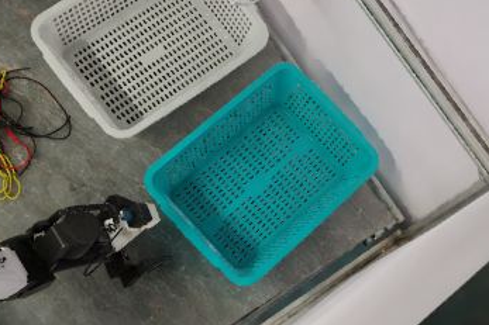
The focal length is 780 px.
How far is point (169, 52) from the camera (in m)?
1.472
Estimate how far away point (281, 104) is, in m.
1.485
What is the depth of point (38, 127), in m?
1.388
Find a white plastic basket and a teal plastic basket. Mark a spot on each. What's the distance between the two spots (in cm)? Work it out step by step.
White plastic basket: at (41, 34), depth: about 132.9 cm
Teal plastic basket: at (267, 258), depth: about 133.8 cm
Offset in the image plane: about 54.3 cm
Depth offset = 133.8 - 132.9 = 0.9 cm
Distance = sqrt(offset in the image plane^2 + depth offset^2) = sqrt(54.3^2 + 0.9^2) = 54.3 cm
